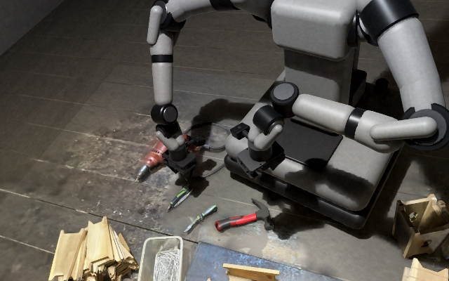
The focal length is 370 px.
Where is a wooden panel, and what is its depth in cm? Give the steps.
Location: (95, 253)
Endpoints: (87, 244), (111, 240)
Size in pixels = sqrt((111 - 87)^2 + (244 - 240)^2) = 24 px
True size ≈ 7.5 cm
Depth = focal length * true size / size in pixels = 370 * 7.5 / 24 = 115.6 cm
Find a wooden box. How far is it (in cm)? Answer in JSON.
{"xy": [426, 232], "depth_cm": 92.3}
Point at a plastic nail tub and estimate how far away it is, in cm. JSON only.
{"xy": [156, 242], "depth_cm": 113.7}
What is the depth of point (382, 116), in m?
0.698
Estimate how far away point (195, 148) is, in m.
1.406
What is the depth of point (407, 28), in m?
0.650
